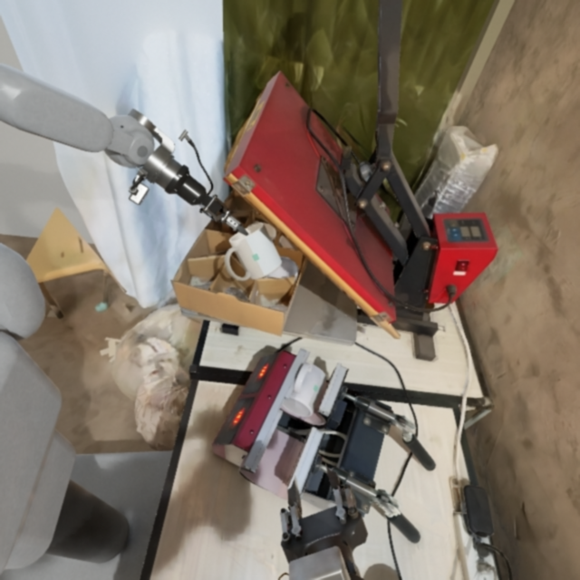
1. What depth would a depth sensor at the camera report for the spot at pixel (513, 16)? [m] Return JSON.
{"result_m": 1.101}
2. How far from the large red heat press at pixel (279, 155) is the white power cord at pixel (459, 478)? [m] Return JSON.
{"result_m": 0.822}
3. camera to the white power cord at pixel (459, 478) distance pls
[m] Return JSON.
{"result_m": 0.838}
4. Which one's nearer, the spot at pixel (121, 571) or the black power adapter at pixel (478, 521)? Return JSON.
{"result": "black power adapter at pixel (478, 521)"}
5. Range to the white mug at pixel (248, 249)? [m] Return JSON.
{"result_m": 0.750}
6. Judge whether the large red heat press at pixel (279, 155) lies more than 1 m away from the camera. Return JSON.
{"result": false}
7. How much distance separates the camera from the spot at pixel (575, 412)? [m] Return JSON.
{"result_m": 0.753}
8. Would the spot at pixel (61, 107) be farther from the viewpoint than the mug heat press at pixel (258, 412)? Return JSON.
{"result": false}
